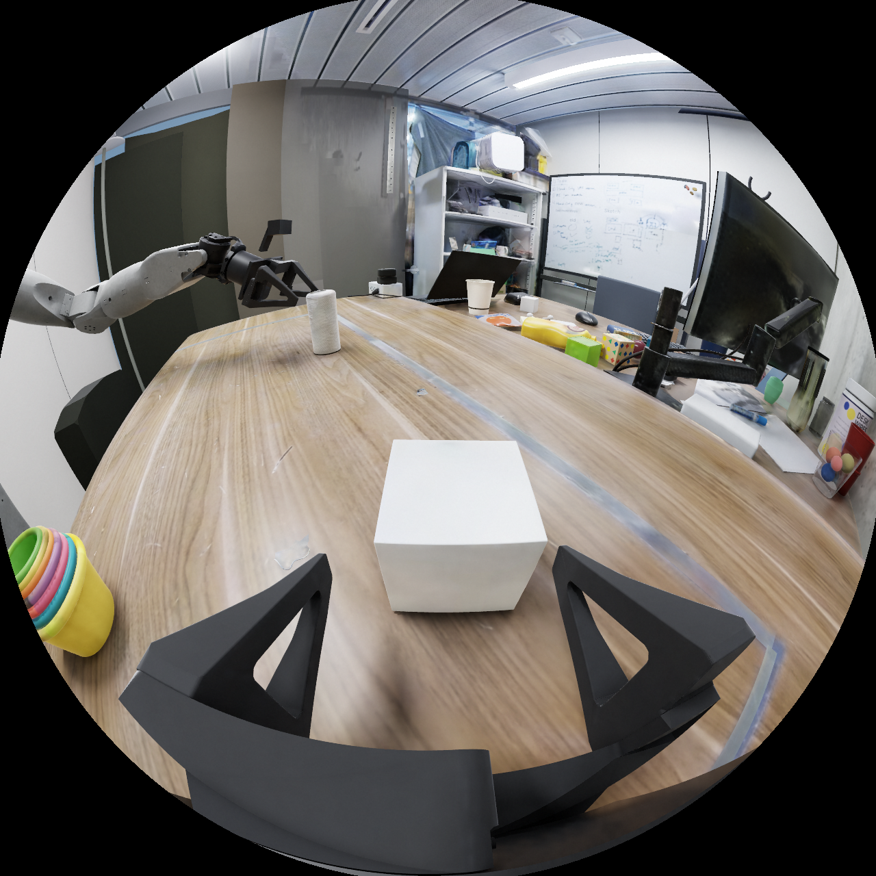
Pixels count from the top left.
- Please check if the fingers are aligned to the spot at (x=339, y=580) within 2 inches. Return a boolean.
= false
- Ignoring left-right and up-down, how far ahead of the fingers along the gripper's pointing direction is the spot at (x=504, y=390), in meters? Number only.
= 0.270
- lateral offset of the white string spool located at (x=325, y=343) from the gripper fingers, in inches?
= left: 6.7
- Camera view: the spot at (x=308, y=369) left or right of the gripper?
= left
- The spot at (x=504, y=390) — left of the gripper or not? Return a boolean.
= false
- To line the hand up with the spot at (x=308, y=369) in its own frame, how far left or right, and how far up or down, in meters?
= left: 0.181; up: 0.025
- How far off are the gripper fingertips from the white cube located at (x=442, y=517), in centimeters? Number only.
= 1.9
